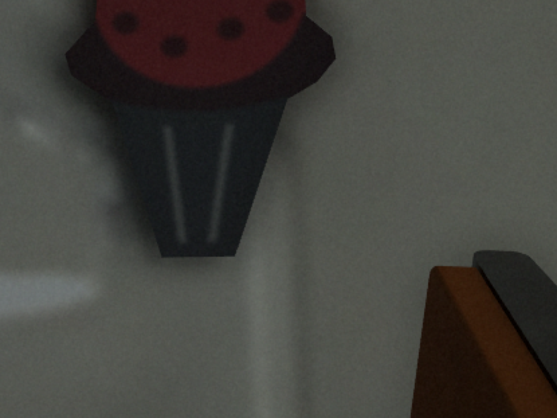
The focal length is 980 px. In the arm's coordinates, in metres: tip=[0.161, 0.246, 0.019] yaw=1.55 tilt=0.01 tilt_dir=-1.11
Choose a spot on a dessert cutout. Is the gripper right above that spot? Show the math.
Dessert cutout: at (200, 49)
Going straight down, the gripper lands at: (167, 187)
Offset right in the picture ≈ 0.003 m
Offset up in the picture ≈ 0.015 m
Picture right, in the arm's axes = (cos(yaw), sin(yaw)) = (cos(1.55), sin(1.55)) = (0.021, 1.000)
Picture up, in the arm's axes = (-sin(yaw), cos(yaw)) = (-1.000, 0.021)
Move = offset right × picture right + offset up × picture up = 0.003 × (0.021, 1.000) + 0.015 × (-1.000, 0.021) = (-0.015, 0.003) m
Goal = tip + move = (0.161, 0.246) + (-0.015, 0.003) = (0.146, 0.249) m
Length of the move = √((-0.015)² + 0.003²) = 0.015 m
Lined up (within 0.02 m)? 0.015 < 0.02, so yes
